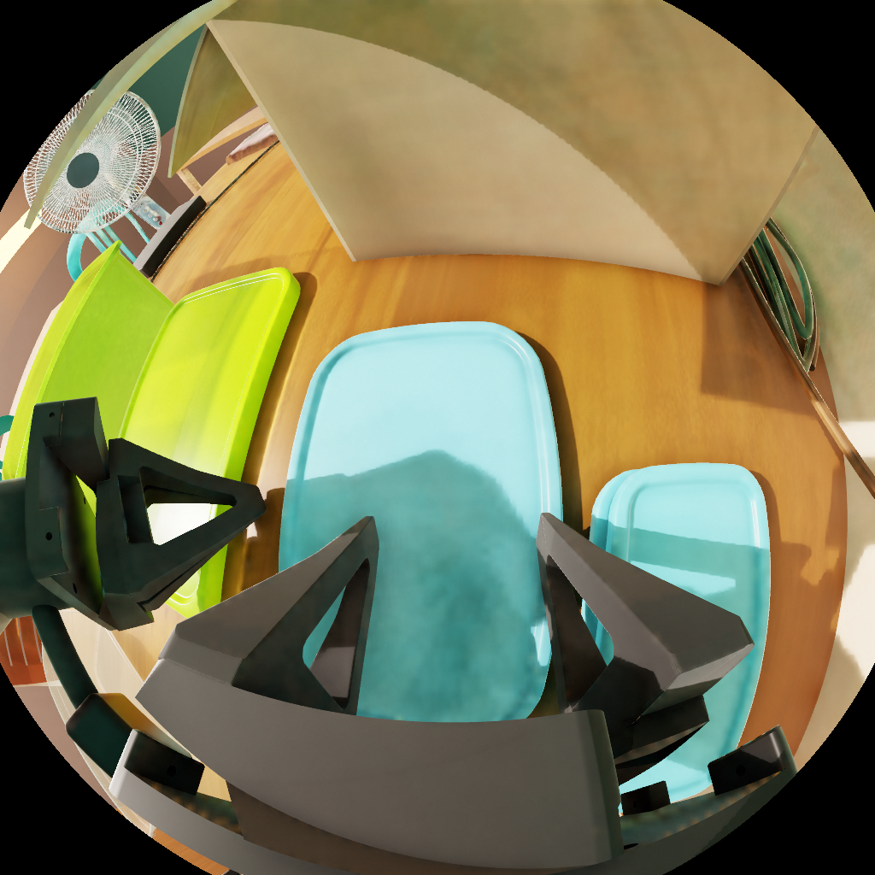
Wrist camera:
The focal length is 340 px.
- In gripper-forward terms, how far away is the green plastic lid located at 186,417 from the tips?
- 7.2 cm.
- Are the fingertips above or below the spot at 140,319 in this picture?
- Below.
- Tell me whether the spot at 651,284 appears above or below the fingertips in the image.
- Above.
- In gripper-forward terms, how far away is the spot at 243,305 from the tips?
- 12.7 cm.
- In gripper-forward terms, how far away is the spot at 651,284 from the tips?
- 9.1 cm.
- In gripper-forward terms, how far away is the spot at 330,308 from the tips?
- 11.4 cm.
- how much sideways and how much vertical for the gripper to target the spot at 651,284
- 11.0 cm to the right / 8.8 cm up.
